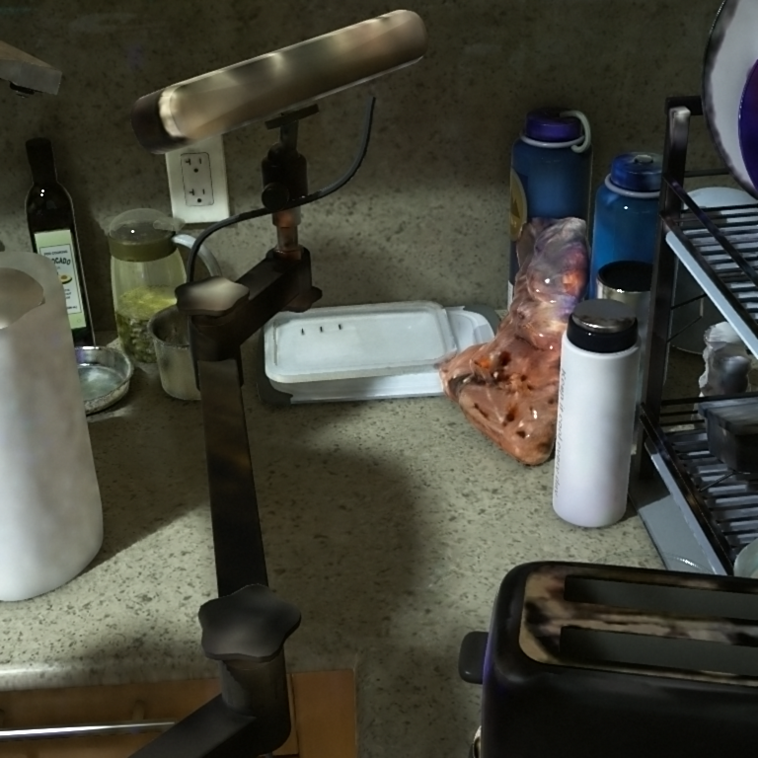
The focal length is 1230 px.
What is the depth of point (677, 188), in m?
1.067
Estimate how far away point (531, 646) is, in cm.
80.1
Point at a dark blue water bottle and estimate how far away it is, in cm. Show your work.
Location: (556, 162)
Endpoints: (510, 207), (589, 212)
Apparent span = sqrt((589 - 510)**2 + (212 - 207)**2) = 79 px
Physical span ~ 9.3 cm
Distance = focal length * physical span / apparent span = 1230 * 9.3 / 79 = 144.8 cm
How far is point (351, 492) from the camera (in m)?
1.274
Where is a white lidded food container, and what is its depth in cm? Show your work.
Location: (409, 330)
Endpoints: (264, 348), (451, 333)
Apparent span = sqrt((451 - 264)**2 + (348 - 333)**2) = 188 px
Physical span ~ 23.0 cm
Distance = focal length * physical span / apparent span = 1230 * 23.0 / 188 = 150.5 cm
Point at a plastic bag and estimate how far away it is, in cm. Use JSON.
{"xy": [506, 402], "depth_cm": 132.9}
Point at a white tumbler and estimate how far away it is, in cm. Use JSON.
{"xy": [598, 372], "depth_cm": 111.9}
